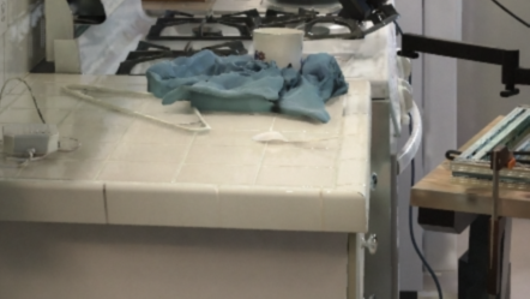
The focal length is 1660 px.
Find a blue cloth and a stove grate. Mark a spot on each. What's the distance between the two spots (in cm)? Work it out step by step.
Blue cloth: at (265, 94), depth ≈ 268.8 cm
Stove grate: at (283, 22), depth ≈ 329.8 cm
Gap across the image ≈ 11.7 cm
Depth gap = 329.8 − 268.8 = 61.0 cm
Distance = √(gap across the image² + depth gap²) = √(11.7² + 61.0²) = 62.1 cm
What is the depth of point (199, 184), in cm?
226.6
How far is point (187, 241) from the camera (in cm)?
227.2
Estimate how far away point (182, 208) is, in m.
2.238
